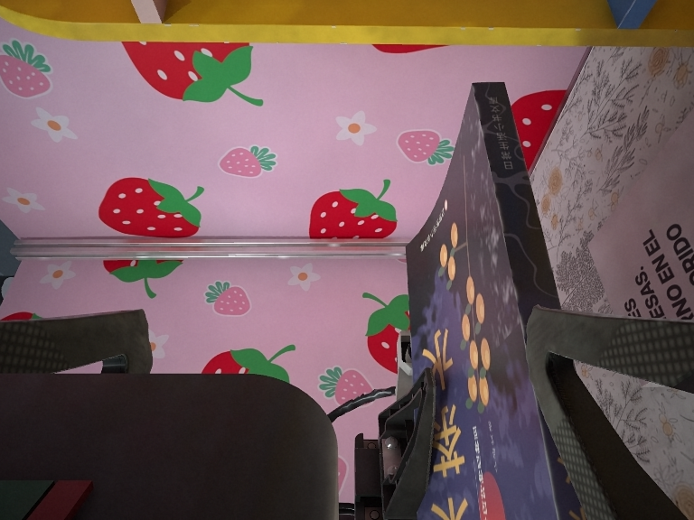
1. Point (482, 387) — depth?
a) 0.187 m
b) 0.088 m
a) 0.187 m
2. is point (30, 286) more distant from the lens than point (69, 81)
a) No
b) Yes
b) Yes
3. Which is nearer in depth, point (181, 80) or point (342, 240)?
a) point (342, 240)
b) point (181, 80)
b) point (181, 80)
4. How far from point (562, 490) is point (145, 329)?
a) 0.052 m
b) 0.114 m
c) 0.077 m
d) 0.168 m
b) 0.114 m
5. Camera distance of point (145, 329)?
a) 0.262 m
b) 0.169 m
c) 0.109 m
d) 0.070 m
c) 0.109 m
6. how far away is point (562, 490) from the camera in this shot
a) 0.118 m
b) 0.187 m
a) 0.118 m
